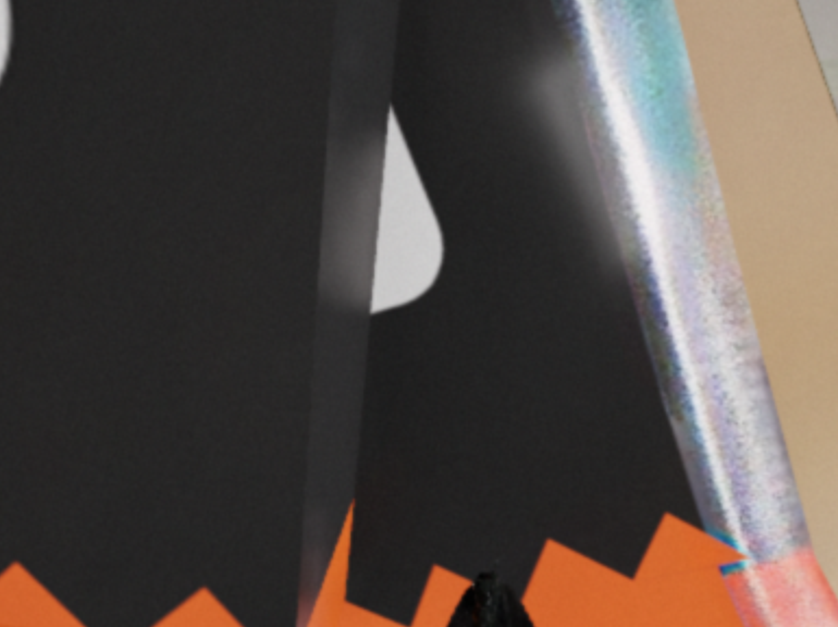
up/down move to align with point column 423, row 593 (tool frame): Down by 1.0 inches
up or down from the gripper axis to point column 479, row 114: Up
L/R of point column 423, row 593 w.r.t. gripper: Left
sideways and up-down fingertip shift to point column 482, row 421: Left by 0.0 inches; up by 0.6 inches
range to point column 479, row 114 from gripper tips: 2.9 inches
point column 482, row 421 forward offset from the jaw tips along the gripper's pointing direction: 1.2 inches
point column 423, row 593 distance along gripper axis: 1.2 inches
